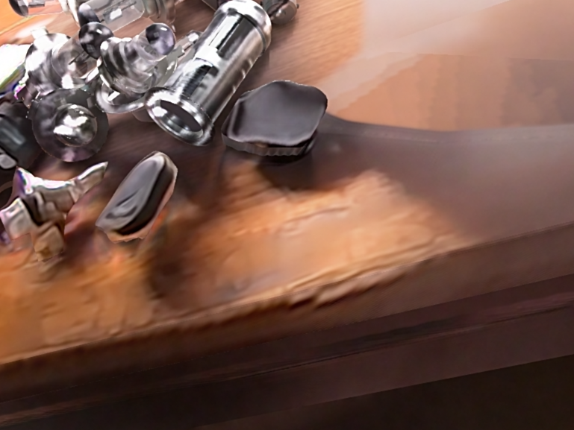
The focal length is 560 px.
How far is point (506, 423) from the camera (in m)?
0.841
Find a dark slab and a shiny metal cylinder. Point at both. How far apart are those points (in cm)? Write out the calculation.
Dark slab: pixel (259, 116), depth ≈ 20.5 cm
Shiny metal cylinder: pixel (248, 31), depth ≈ 23.1 cm
Difference in the image plane ≈ 4.0 cm
Depth difference = 23.1 − 20.5 = 2.6 cm
Distance = √(difference in the image plane² + depth difference²) = √(4.0² + 2.6²) = 4.8 cm
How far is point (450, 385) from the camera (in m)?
0.897
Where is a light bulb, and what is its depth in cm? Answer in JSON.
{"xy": [126, 70], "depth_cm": 21.6}
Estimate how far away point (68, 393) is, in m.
0.273
